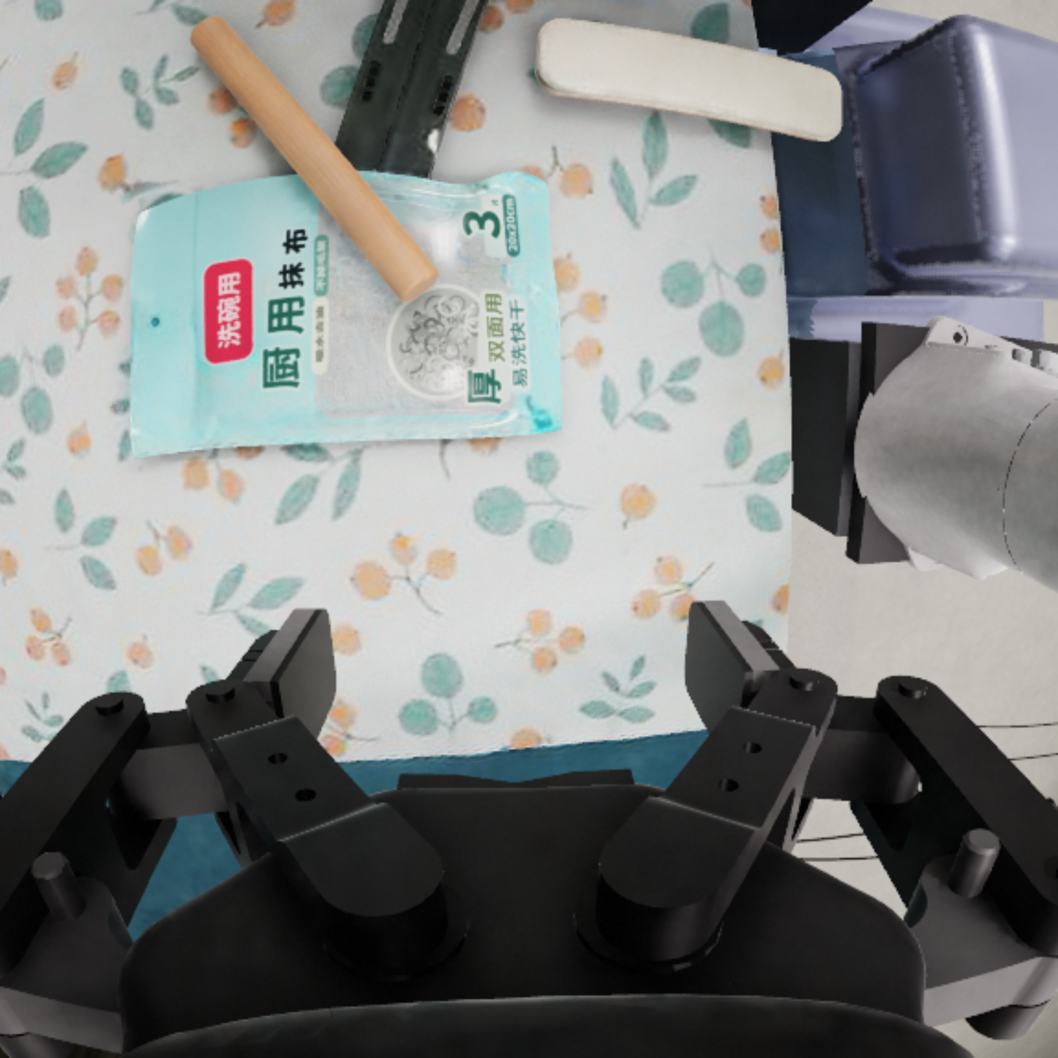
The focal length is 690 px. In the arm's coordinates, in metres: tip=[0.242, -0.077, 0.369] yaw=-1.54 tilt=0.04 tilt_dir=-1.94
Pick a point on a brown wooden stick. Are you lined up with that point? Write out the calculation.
Brown wooden stick: pixel (278, 101)
Spot straight below the gripper: (486, 438)
Gap right in the image ~ -0.118 m
Gap up in the image ~ 0.211 m
Image right, in the arm's axes = (cos(yaw), sin(yaw)) = (cos(-1.54), sin(-1.54)) = (0.031, -1.000)
Image up, in the arm's axes = (-sin(yaw), cos(yaw)) = (1.000, 0.031)
Move = gap right * image right + gap up * image up = -0.118 * (0.031, -1.000) + 0.211 * (1.000, 0.031) = (0.207, 0.125) m
Goal = tip + move = (0.242, -0.077) + (0.207, 0.125) = (0.449, 0.048) m
Length of the move = sqrt(0.207**2 + 0.125**2) = 0.242 m
Lined up (within 0.02 m)? 0.242 >= 0.02, so no
